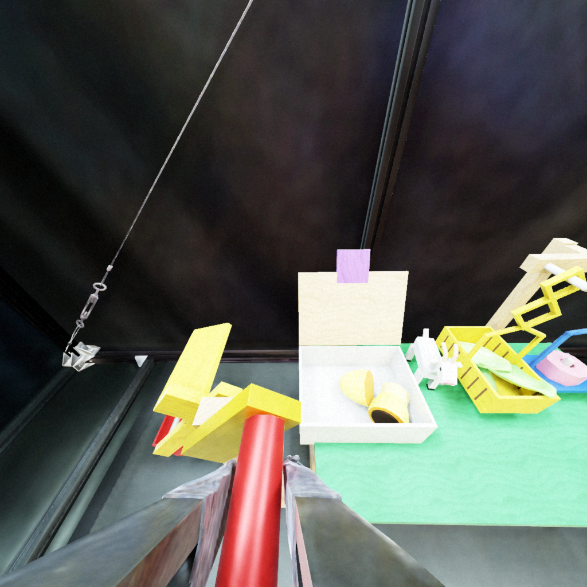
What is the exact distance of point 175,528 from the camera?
45 mm

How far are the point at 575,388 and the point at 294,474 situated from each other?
0.352 metres

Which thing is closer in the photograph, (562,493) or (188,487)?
(188,487)

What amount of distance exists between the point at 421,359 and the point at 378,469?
0.400 ft

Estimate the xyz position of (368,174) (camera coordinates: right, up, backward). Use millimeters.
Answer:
(93, 148, -260)

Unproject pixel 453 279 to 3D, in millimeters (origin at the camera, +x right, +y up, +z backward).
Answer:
(271, 24, -355)

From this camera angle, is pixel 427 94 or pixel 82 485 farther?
pixel 82 485

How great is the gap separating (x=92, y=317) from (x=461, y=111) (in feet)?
2.156

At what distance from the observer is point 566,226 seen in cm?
29.8

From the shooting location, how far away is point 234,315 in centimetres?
41.2

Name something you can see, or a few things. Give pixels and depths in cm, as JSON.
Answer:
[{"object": "white goat", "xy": [437, 370], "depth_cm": 21.5}, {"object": "basket", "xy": [509, 400], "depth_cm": 20.0}, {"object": "toy corn leaf", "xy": [542, 387], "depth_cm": 20.5}]

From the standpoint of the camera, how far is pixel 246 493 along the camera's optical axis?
64mm

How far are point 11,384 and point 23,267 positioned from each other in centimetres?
20.8

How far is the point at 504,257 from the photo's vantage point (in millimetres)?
329

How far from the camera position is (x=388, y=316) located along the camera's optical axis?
24.8 centimetres

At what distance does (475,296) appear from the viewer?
37.7 cm

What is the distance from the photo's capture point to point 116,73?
208 mm

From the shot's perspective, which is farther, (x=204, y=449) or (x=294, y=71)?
(x=294, y=71)
